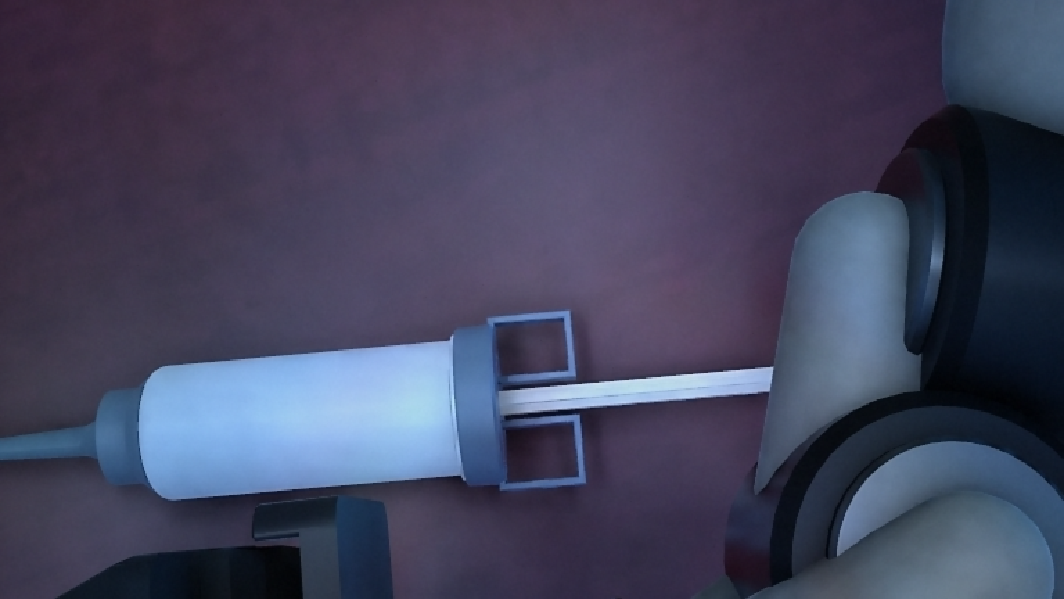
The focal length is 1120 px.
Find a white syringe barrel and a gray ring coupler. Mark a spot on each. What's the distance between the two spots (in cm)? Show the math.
White syringe barrel: at (324, 426), depth: about 34.3 cm
Gray ring coupler: at (108, 436), depth: about 35.1 cm
Offset in the image plane: about 6.9 cm
Depth offset = 35.1 - 34.3 = 0.8 cm
Distance = sqrt(offset in the image plane^2 + depth offset^2) = sqrt(6.9^2 + 0.8^2) = 6.9 cm
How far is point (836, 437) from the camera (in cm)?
18.5
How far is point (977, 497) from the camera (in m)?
0.17
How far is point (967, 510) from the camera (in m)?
0.17
